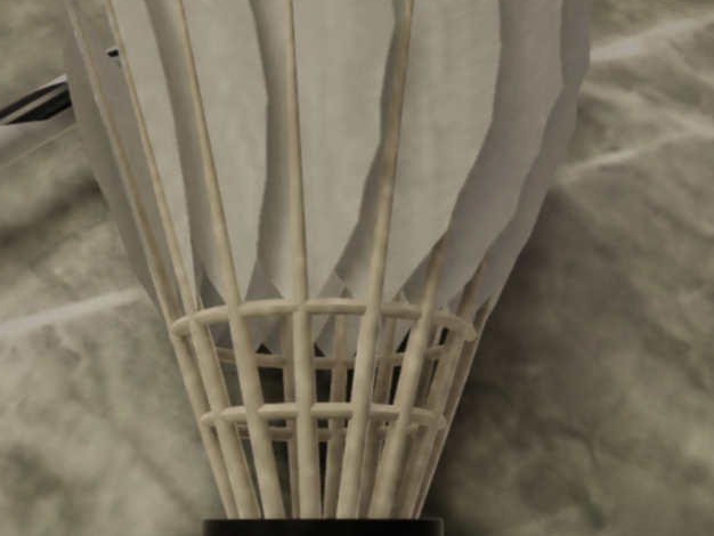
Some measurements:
Checking: how far is the surface at <573, 71> from my camera right now? Measure in cm.
~10.7cm
Depth reading at the surface at <189, 0>? Measure in cm.
~9.0cm
Could you check if the surface at <202, 189> is closer to the camera than 4cm?
No
The surface at <598, 456> or the surface at <454, 9>, farther from camera?
The surface at <598, 456>
Compared with the surface at <374, 79>, is the surface at <602, 511> closer to the camera?
No
Length of the straight line joining the surface at <202, 189> and the surface at <374, 79>? Measure in cm.
~2.1cm
